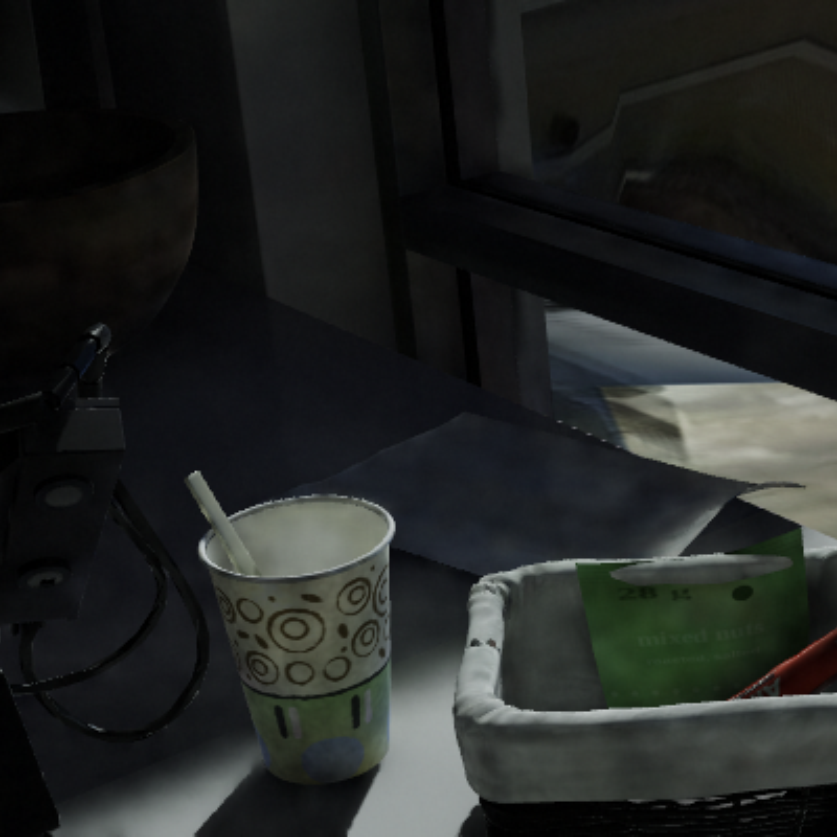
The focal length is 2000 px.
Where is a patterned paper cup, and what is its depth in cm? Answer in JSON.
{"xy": [302, 616], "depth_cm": 87.9}
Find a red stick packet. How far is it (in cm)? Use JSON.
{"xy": [817, 662], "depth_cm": 82.7}
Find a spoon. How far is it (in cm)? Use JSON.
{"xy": [239, 557], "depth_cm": 91.9}
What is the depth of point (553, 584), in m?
0.907
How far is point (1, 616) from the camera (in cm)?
81.9
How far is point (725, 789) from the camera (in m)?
0.793
